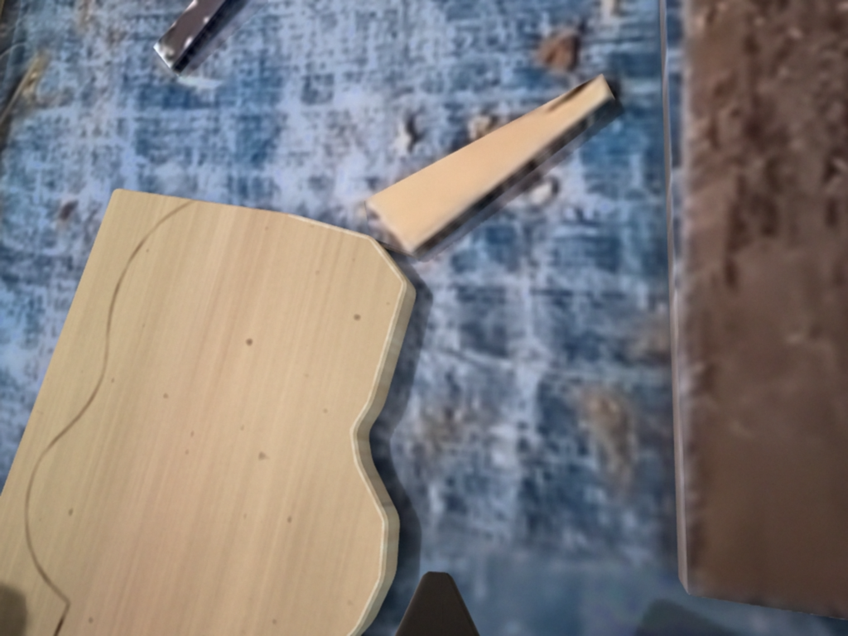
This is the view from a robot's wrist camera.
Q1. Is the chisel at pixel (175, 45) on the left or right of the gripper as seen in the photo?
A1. Left.

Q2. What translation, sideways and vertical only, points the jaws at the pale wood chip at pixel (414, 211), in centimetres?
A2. 0.8cm left; 5.0cm up.

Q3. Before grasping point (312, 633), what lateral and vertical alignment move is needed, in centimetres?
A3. 3.4cm left; 5.5cm down.

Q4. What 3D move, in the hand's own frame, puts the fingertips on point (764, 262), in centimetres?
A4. 7.8cm right; 4.6cm up; 5.9cm forward.

